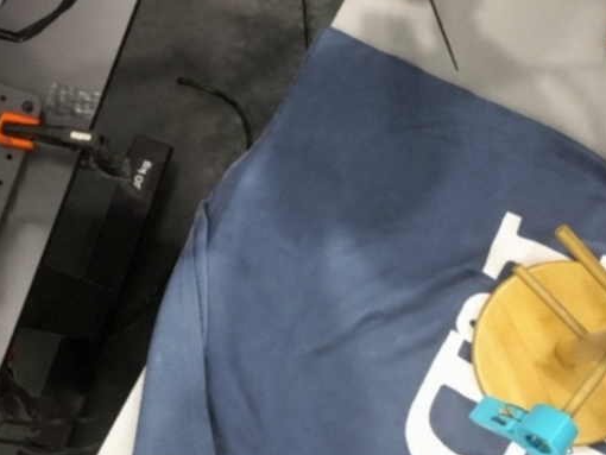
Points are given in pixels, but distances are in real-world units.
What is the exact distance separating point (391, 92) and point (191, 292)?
263 millimetres

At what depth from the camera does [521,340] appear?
98.8cm

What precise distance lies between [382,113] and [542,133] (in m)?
0.148

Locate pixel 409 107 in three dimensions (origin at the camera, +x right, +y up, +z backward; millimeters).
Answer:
(99, 112, -1037)

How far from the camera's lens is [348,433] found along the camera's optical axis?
99.5 centimetres

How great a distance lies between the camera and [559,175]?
1.016 metres

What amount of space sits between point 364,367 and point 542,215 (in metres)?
0.213

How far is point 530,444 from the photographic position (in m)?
0.779

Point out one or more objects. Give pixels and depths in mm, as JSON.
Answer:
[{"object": "wooden stand", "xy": [547, 342], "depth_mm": 987}, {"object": "light blue clothespin", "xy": [562, 436], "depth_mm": 730}]

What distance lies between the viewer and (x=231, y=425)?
99.8 centimetres

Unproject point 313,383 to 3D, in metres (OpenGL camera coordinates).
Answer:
(0.009, -0.140, -1.003)

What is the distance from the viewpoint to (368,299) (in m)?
1.008

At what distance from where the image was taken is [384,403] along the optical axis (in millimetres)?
998

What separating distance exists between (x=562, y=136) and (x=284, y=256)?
0.277 meters

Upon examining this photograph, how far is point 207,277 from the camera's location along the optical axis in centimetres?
101.7
